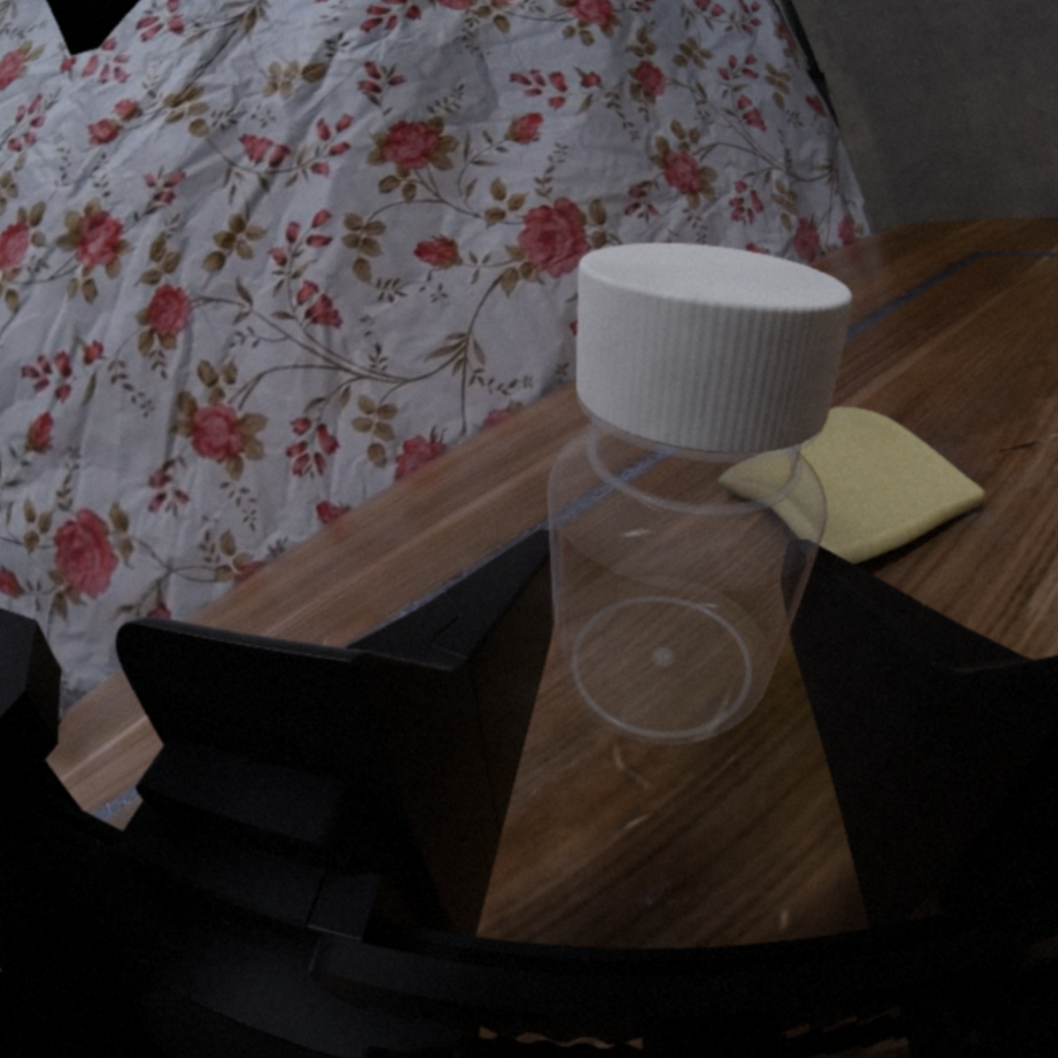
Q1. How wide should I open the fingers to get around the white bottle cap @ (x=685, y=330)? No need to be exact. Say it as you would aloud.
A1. three centimetres

